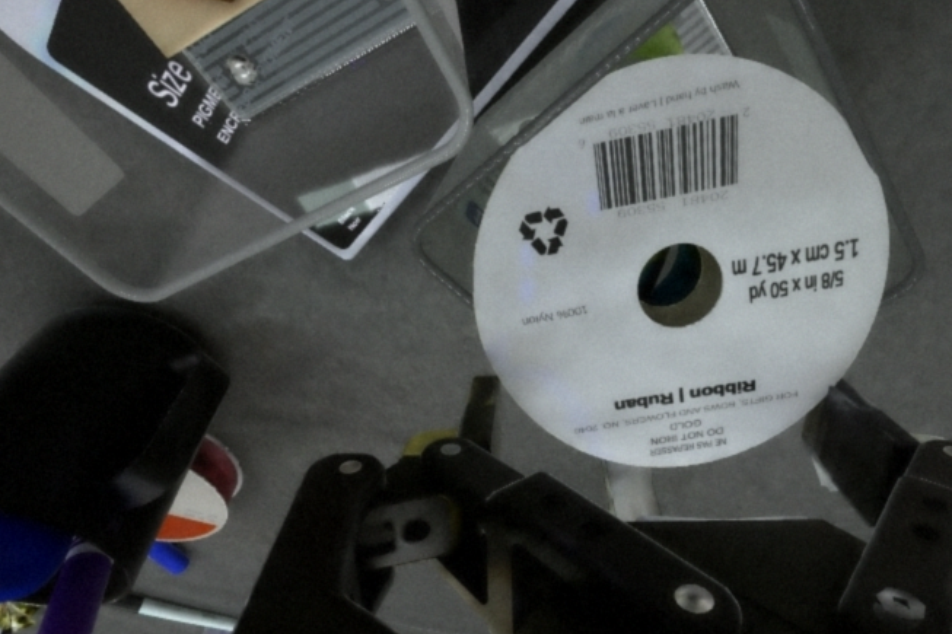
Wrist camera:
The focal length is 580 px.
From the current fingertip position, the black cup seen at (120, 461) is reached by moving 0.187 m to the left, 0.043 m down and 0.028 m forward.
The forward offset of the point at (124, 312) from the gripper's fingertips along the gripper's pointing direction is 0.083 m.
Only counting the approach direction, the point at (942, 238) is forward of the fingertip plane by 0.079 m.
